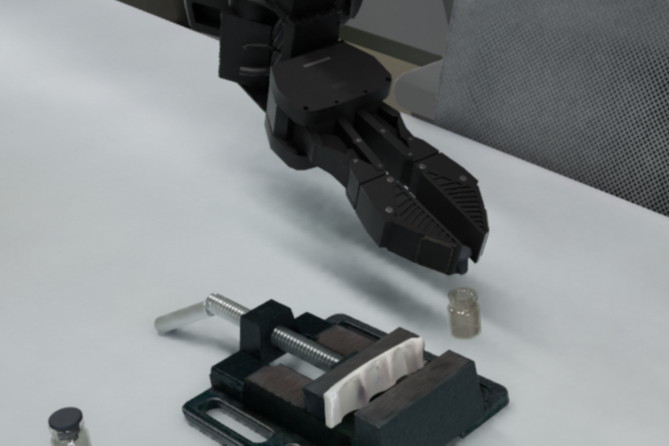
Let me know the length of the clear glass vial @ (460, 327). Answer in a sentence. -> The longest visible dimension of the clear glass vial @ (460, 327) is 3.4 centimeters.
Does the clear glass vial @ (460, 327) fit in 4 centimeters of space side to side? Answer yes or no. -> yes
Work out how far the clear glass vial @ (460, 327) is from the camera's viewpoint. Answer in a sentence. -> The clear glass vial @ (460, 327) sits 74.6 centimeters from the camera.
